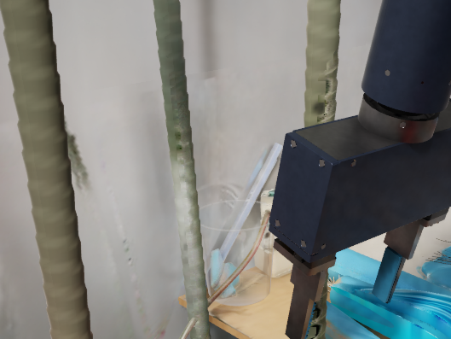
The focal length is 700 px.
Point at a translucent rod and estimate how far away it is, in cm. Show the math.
Location: (257, 184)
Edge pixels: (250, 199), (279, 144)
Span in the image = √((279 - 250)² + (199 - 144)²) = 62 px
True span ≈ 7.7 cm
Depth = focal length · true span / span in the image = 700 · 7.7 / 62 = 86.9 cm
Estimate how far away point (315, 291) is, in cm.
48.9
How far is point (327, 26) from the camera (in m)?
0.52
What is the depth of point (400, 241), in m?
0.56
